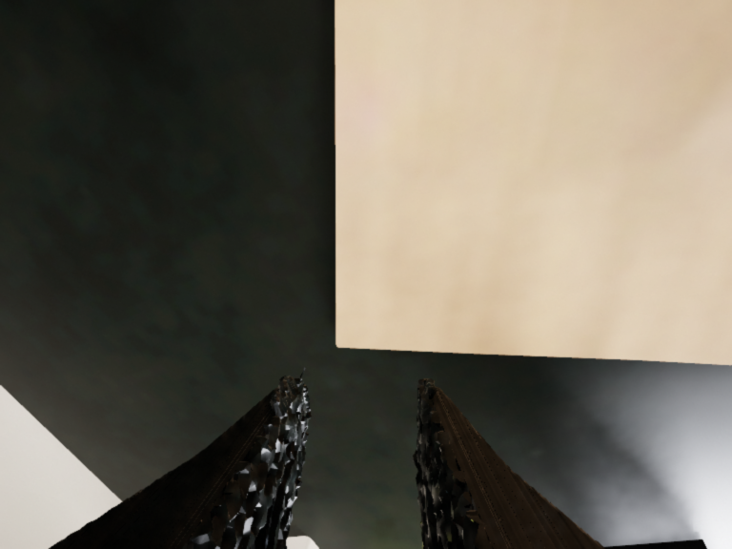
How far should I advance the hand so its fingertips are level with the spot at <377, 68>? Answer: 2.9 cm
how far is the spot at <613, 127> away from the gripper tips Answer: 8.1 cm
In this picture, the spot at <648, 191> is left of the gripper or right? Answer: right
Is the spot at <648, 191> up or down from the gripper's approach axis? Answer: up
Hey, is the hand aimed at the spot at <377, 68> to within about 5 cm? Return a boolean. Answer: false
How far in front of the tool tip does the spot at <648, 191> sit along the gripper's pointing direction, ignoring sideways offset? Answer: 2.2 cm
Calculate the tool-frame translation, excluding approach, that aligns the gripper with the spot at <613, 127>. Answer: right 5.2 cm and up 5.7 cm
